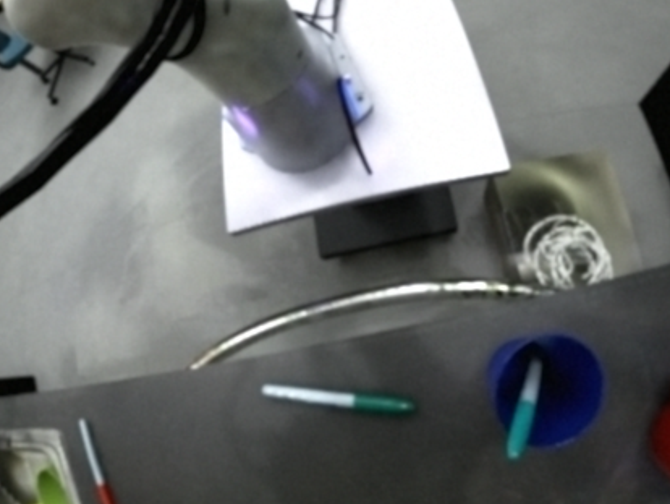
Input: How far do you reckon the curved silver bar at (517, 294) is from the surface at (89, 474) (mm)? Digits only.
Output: 617
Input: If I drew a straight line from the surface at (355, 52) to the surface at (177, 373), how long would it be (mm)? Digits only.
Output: 468
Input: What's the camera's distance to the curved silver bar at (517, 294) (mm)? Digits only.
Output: 401
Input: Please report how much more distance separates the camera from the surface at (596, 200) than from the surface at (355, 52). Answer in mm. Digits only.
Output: 350
